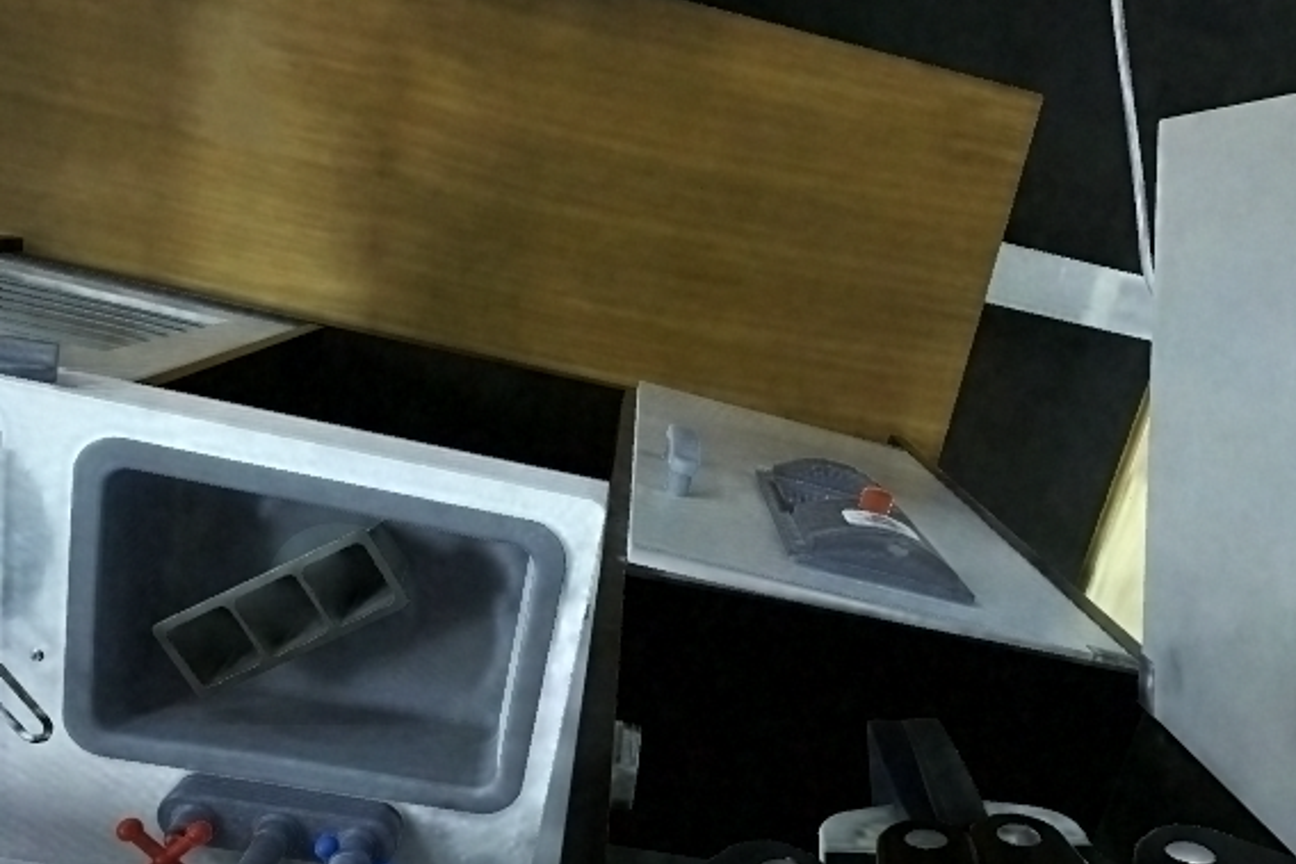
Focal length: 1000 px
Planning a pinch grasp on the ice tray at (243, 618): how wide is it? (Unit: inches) 2.0
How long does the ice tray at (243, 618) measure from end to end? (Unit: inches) 5.4
